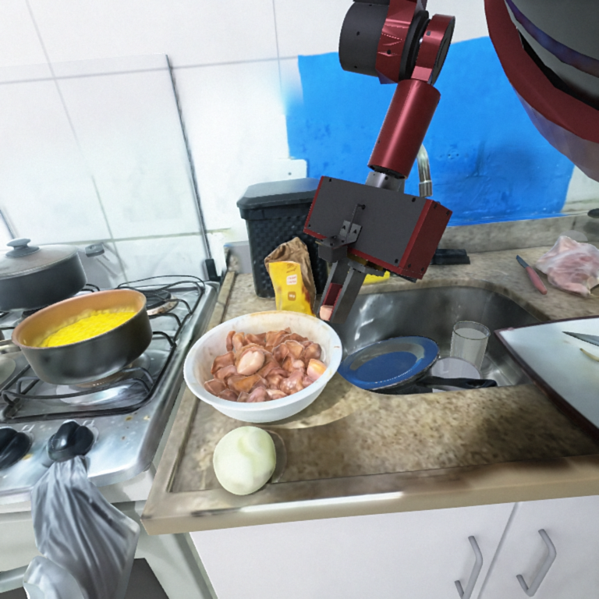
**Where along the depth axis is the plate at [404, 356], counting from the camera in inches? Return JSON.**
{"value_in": 27.3}

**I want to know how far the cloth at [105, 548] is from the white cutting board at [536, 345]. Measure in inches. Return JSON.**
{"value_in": 25.1}

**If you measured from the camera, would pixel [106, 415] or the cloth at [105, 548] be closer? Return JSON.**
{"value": "cloth at [105, 548]"}

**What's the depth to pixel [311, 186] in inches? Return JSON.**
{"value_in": 25.7}

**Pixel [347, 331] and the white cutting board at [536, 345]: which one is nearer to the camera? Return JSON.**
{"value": "white cutting board at [536, 345]"}

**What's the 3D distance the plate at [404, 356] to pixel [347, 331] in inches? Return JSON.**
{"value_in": 5.5}

